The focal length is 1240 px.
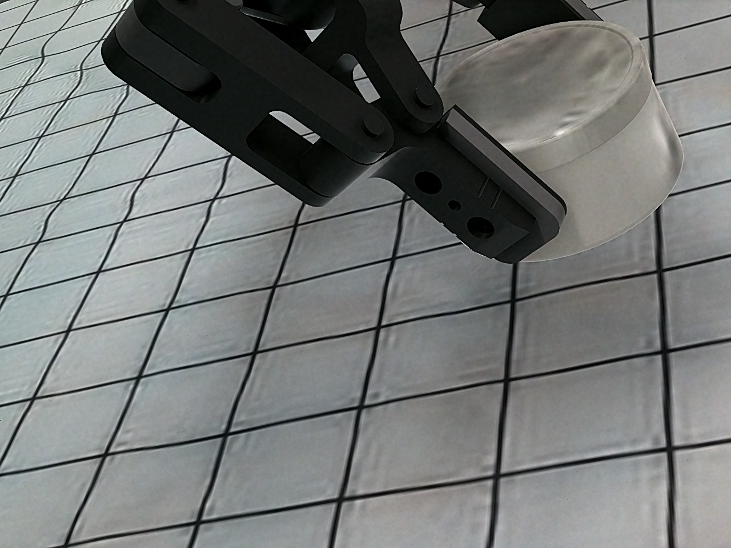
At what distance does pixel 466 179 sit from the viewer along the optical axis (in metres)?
0.28

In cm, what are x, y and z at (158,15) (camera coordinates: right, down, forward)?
(-4.0, -5.0, 24.1)

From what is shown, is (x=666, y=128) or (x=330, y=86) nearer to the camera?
(x=330, y=86)

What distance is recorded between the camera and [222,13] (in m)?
0.25

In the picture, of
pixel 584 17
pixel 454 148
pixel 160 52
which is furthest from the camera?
pixel 584 17

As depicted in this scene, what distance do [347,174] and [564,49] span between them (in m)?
0.08

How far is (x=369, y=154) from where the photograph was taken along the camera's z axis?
0.26 meters

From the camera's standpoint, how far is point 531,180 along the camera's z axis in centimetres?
28.1

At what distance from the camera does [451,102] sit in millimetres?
312

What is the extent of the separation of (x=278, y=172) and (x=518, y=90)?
7.2cm

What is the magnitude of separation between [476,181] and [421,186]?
0.51 inches

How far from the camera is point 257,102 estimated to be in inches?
9.91

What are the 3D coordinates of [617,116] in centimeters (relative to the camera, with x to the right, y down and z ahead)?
(5.8, -3.6, 28.3)

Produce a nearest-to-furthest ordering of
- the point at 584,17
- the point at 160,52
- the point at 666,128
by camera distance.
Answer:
the point at 160,52 → the point at 666,128 → the point at 584,17

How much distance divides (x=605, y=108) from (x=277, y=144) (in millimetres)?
75

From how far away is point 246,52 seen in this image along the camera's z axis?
24.6 cm

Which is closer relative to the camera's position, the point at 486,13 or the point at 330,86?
the point at 330,86

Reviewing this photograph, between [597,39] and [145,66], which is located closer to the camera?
[145,66]

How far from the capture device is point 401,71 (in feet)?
0.89

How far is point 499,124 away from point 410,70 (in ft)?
0.11

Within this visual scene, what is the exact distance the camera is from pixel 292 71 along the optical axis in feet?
0.82

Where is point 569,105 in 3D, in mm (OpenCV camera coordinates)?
(48, -39, 288)

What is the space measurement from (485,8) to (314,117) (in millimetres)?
103
